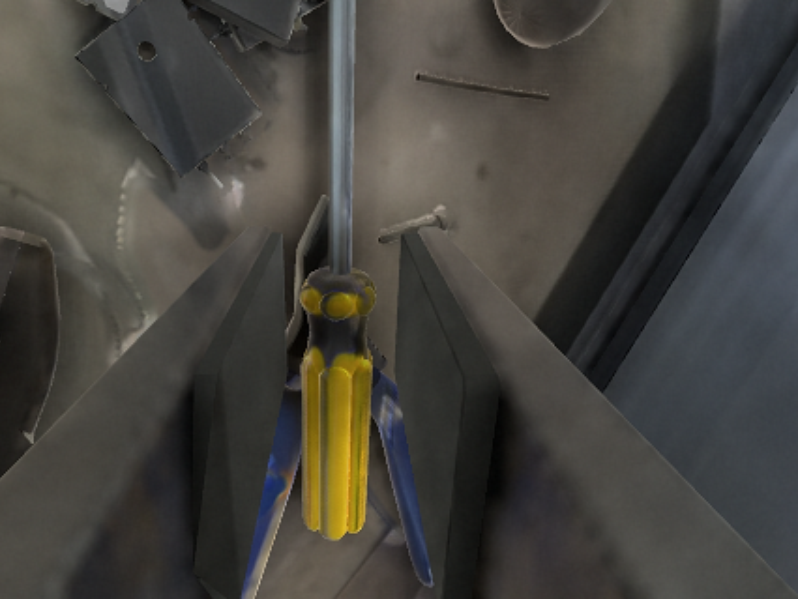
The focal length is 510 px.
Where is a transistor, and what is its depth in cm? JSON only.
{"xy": [206, 103], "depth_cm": 9.4}
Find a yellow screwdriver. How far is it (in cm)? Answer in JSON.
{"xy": [345, 296], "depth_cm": 10.4}
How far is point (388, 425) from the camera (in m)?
0.135
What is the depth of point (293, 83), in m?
0.106
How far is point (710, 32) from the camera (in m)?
0.151
